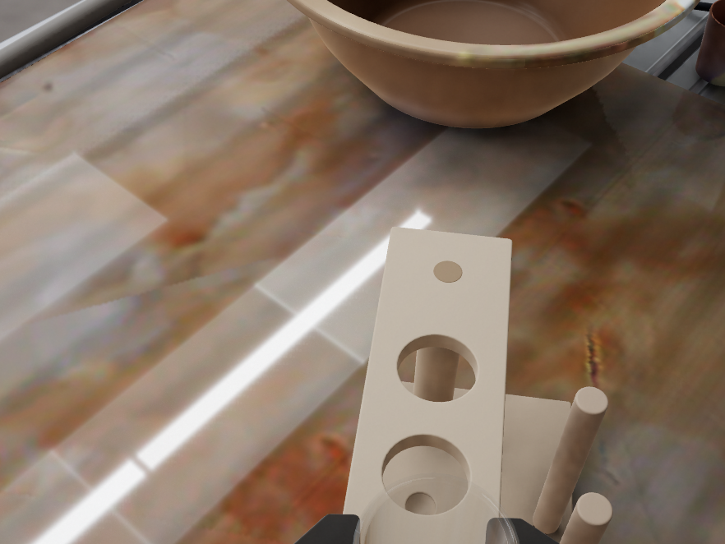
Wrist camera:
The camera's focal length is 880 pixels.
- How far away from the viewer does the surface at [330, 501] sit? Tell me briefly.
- About 11.1 inches from the camera.
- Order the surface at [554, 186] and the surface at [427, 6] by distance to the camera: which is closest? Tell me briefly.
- The surface at [554, 186] is closer.
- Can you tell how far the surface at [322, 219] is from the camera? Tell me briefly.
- The depth is 14.3 inches.
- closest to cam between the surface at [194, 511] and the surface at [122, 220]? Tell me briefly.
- The surface at [194, 511], by the look of it.
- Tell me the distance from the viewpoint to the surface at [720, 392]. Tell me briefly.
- I'd estimate 12.2 inches.
